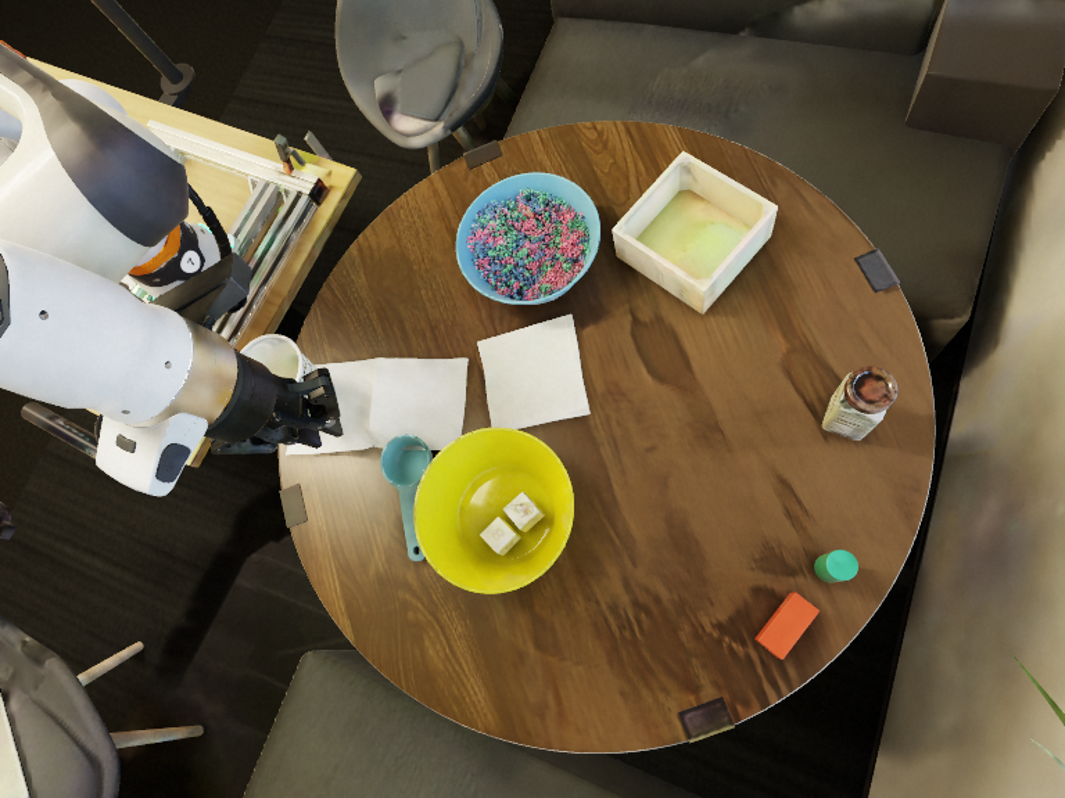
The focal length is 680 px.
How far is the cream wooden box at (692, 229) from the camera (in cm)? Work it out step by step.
Actual span ≈ 14.4 cm
Opposite edges: (656, 283), (729, 177)
Span in the image = √((729 − 656)² + (283 − 177)²) = 129 px
Depth = focal length × actual span ÷ span in the image = 680 × 14.4 ÷ 129 = 75.9 cm
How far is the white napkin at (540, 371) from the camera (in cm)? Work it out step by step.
Actual span ≈ 11.9 cm
Opposite edges: (485, 382), (580, 364)
Span in the image = √((580 − 485)² + (382 − 364)²) = 97 px
Depth = focal length × actual span ÷ span in the image = 680 × 11.9 ÷ 97 = 83.4 cm
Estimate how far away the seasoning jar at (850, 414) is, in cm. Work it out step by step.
Actual span ≈ 5.2 cm
Opposite edges: (832, 395), (867, 433)
Span in the image = √((867 − 832)² + (433 − 395)²) = 52 px
Depth = focal length × actual span ÷ span in the image = 680 × 5.2 ÷ 52 = 68.0 cm
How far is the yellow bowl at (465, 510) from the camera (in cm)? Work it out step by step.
Actual span ≈ 17.5 cm
Opposite edges: (435, 569), (553, 451)
Span in the image = √((553 − 435)² + (569 − 451)²) = 167 px
Depth = focal length × actual span ÷ span in the image = 680 × 17.5 ÷ 167 = 71.3 cm
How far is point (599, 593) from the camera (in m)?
0.736
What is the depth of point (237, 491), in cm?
205.1
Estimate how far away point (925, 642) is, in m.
1.370
